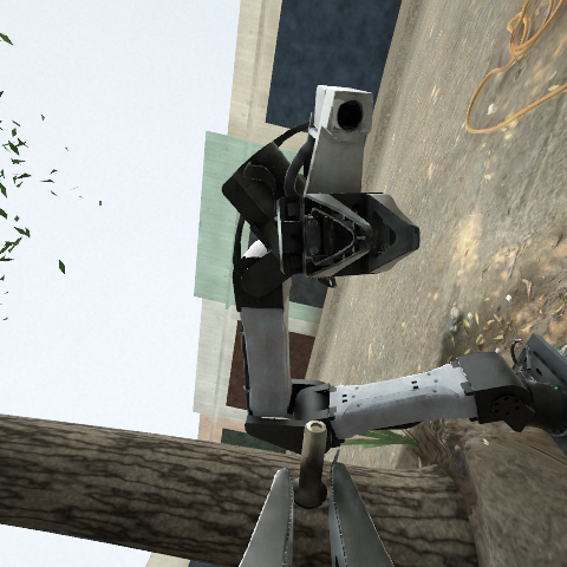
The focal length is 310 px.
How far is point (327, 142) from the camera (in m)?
0.236
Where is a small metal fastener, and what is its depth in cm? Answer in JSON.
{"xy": [311, 486], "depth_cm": 8.1}
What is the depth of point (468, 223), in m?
1.649
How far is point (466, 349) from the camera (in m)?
1.432
